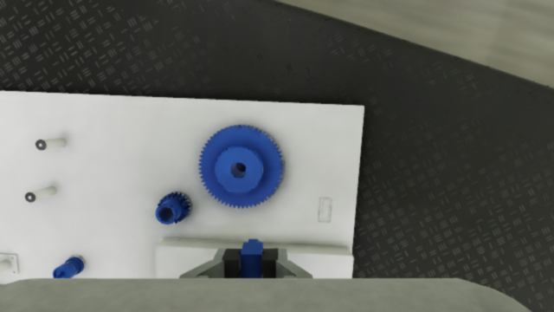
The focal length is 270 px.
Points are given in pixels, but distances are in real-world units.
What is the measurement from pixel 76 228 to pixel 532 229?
368 millimetres

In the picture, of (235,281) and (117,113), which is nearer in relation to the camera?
(235,281)

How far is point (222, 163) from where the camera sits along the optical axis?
18.6cm

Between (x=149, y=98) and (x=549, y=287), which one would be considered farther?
(x=549, y=287)

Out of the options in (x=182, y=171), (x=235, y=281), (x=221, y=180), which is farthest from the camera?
(x=182, y=171)

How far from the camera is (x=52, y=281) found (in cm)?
10.8

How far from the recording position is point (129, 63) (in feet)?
0.669

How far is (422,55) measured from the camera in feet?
0.642

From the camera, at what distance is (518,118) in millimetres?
202

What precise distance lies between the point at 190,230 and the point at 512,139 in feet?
0.857

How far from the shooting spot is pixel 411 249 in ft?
0.720

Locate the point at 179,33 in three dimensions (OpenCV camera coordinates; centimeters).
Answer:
(-7.3, -9.2, 20.0)

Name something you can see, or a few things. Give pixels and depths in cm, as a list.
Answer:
- blue stepped cylinder [74, 265]: 21.3 cm

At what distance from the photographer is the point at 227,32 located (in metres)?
0.199

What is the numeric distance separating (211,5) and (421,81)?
0.165m

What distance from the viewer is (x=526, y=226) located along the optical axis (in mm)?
215

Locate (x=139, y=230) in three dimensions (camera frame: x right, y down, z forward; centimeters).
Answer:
(-11.0, 6.0, 21.5)
